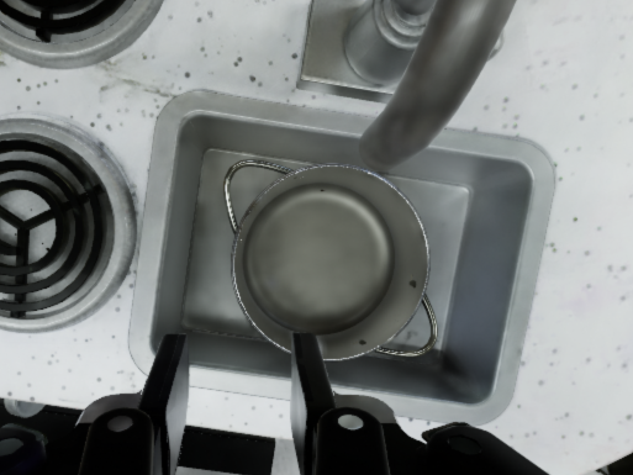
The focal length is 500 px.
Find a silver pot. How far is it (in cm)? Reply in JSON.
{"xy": [360, 260], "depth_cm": 38.6}
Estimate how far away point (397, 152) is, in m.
0.16
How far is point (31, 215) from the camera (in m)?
0.31
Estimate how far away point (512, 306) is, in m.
0.32
